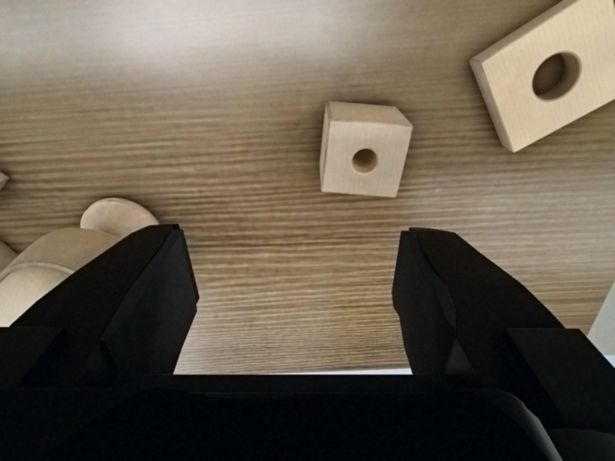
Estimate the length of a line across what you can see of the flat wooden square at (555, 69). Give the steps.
Real size: about 4.4 cm
Edges: (530, 21), (581, 116)
Size in the image = sqrt((581 - 530)^2 + (116 - 21)^2) = 108 px
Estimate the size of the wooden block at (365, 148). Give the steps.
Real size: about 3.9 cm
Edges: (362, 195), (369, 104)
Size in the image = sqrt((369 - 362)^2 + (195 - 104)^2) = 91 px
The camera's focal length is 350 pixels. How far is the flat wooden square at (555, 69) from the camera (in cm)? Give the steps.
Depth = focal length * real size / size in the image = 350 * 4.4 / 108 = 14.3 cm
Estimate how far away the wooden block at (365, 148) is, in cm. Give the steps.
Depth = focal length * real size / size in the image = 350 * 3.9 / 91 = 15.0 cm
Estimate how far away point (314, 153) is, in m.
0.16
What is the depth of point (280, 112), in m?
0.15
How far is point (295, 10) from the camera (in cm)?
13.3
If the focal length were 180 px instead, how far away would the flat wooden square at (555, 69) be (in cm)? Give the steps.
Depth = focal length * real size / size in the image = 180 * 4.4 / 108 = 7.3 cm
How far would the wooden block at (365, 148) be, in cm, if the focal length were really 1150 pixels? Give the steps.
Depth = focal length * real size / size in the image = 1150 * 3.9 / 91 = 49.3 cm
